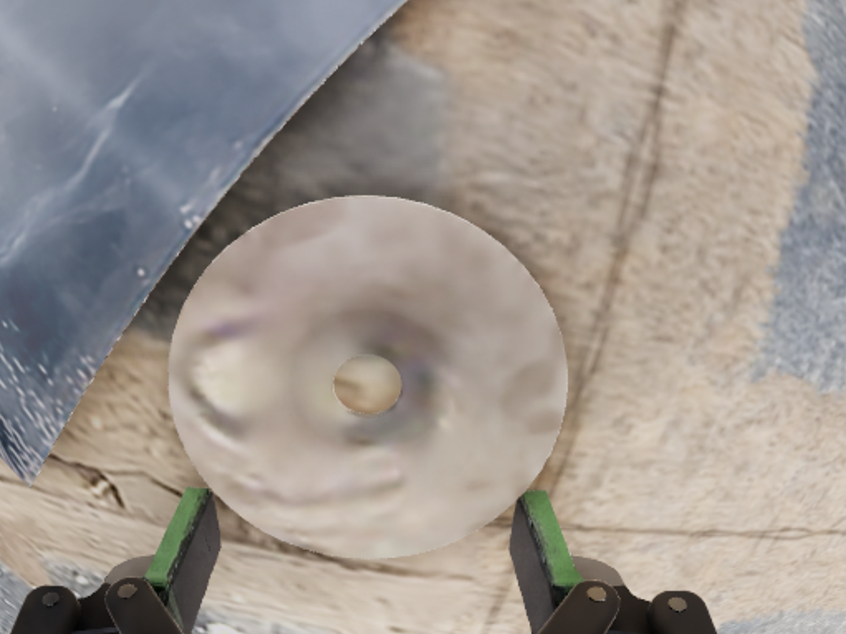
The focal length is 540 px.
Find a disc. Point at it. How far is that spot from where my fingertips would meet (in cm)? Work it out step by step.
Where the fingertips would meet: at (365, 495), depth ≈ 16.1 cm
Disc: at (365, 484), depth ≈ 14.4 cm
Forward = object depth − fingertip depth = 14.4 − 16.1 = -1.7 cm
Right of the fingertips ≈ 0.1 cm
Down from the fingertips ≈ -0.7 cm
Total distance = √(forward² + right² + down²) = √((-1.7)² + 0.1² + (-0.7)²) = 1.8 cm
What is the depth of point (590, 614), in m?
0.10
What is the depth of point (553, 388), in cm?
12.8
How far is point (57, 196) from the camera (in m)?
0.11
